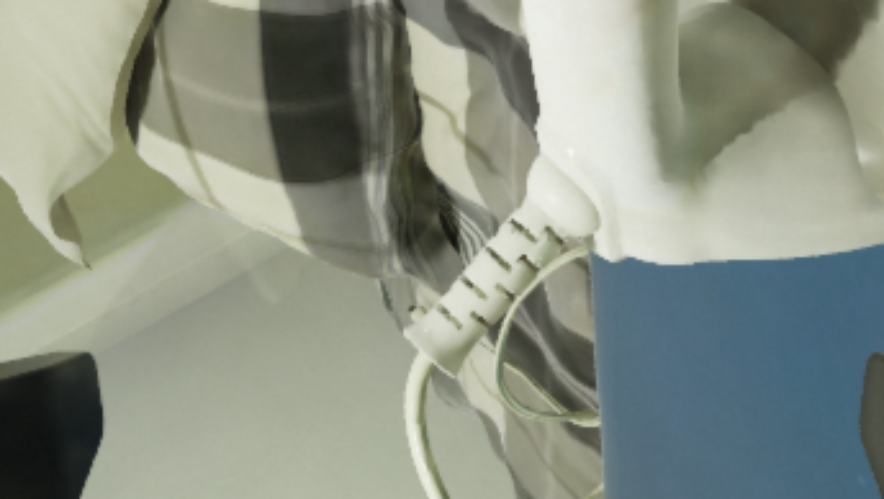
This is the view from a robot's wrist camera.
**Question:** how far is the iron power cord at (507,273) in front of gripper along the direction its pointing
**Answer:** Approximately 11.5 cm

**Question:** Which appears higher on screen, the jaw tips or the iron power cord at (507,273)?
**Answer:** The iron power cord at (507,273)

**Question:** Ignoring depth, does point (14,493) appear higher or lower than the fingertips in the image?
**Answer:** Lower

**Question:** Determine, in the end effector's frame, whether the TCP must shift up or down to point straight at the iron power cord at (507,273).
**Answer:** Down

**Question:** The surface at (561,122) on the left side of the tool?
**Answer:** No

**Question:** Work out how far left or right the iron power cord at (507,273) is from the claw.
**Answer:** Right 0.4 cm

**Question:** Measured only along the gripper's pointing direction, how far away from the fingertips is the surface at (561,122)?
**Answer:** Approximately 11.4 cm

